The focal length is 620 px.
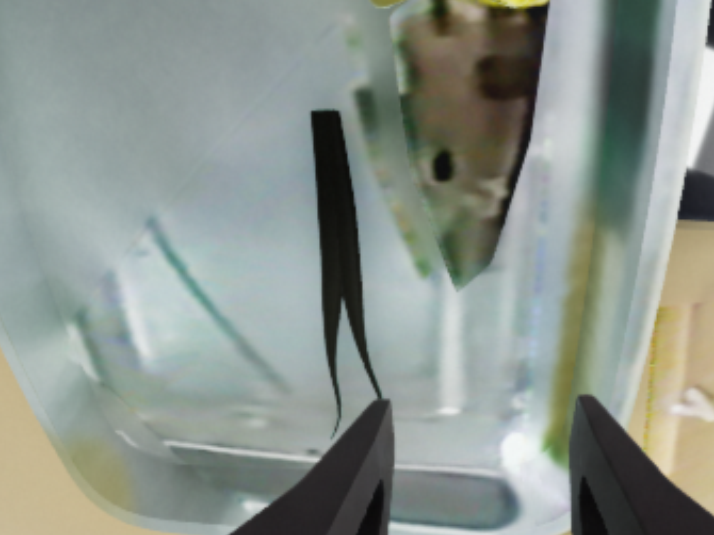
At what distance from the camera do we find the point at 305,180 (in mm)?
167

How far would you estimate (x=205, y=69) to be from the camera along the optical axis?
0.510 feet

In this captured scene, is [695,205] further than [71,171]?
No

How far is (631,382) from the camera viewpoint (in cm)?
15.8

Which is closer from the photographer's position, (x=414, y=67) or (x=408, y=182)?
(x=414, y=67)

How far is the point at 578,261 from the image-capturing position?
0.16 m

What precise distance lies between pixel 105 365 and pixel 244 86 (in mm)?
125

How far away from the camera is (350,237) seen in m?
0.17

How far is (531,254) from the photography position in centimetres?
16.6

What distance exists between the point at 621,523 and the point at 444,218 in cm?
9.9

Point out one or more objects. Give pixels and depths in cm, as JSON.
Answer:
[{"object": "black tweezers", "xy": [344, 273], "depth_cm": 17.6}]

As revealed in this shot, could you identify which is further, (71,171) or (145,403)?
(145,403)

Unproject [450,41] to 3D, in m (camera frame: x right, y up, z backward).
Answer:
(0.020, 0.051, -0.131)

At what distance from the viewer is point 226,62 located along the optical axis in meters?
0.15

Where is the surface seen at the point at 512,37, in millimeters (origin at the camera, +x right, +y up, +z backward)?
(33, 51, -128)

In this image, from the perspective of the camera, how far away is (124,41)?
15.5 centimetres

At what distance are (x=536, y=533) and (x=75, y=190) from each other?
195 millimetres

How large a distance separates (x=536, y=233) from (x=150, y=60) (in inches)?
4.54
